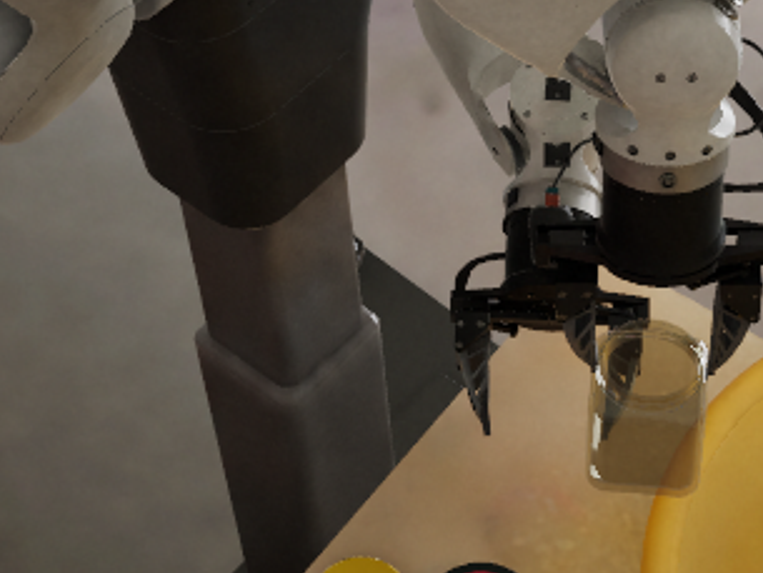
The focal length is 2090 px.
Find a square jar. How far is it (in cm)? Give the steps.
Pixel: (626, 381)
Edge pixels: (640, 492), (654, 320)
Apparent size = sqrt((654 - 640)**2 + (492 - 320)**2) = 173 px
Real size ~ 11.3 cm
Distance from the camera = focal length * real size / apparent size = 2090 * 11.3 / 173 = 136.5 cm
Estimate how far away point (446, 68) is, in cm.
164.7
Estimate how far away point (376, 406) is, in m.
1.85
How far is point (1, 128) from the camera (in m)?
1.19
